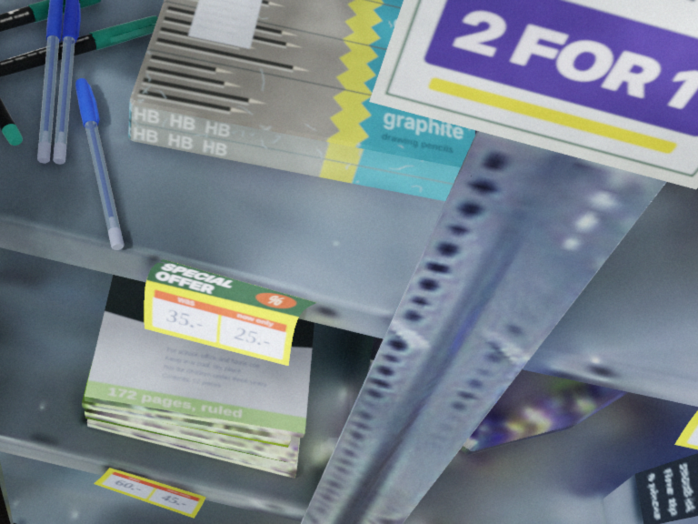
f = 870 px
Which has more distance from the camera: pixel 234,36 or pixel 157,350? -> pixel 157,350
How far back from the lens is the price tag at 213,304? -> 555 mm
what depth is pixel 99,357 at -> 845 mm
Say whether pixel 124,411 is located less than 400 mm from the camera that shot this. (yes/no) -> no
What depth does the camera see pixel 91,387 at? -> 828 mm
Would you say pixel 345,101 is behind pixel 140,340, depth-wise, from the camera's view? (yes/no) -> no
